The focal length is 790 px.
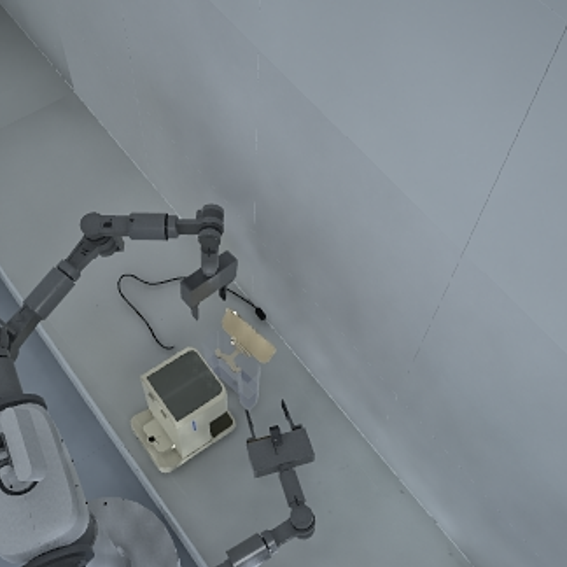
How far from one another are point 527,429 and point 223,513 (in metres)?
1.012

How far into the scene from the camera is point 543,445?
154.4cm

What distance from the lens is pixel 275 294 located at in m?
2.358

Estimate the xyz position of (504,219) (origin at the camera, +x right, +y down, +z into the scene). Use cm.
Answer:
(35.1, -10.1, 126.9)

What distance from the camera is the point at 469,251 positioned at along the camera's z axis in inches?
55.01

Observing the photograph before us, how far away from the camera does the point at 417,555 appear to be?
221.4 centimetres

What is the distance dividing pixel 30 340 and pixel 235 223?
1.484 metres

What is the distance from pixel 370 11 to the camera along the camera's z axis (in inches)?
49.98

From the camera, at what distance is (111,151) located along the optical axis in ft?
9.420

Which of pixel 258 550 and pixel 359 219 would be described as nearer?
pixel 359 219

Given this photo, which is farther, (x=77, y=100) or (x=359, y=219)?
(x=77, y=100)

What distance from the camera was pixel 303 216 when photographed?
189.4cm

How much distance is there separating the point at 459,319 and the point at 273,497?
97.9 centimetres

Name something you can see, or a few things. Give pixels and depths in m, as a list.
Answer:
- water tank (224,350): 2.368 m
- cream appliance (189,380): 2.139 m

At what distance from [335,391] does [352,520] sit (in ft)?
1.232

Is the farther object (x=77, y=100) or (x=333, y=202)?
(x=77, y=100)

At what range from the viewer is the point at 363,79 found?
4.549 ft

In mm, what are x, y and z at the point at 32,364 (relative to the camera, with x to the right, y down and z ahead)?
(-1059, 344, 3324)
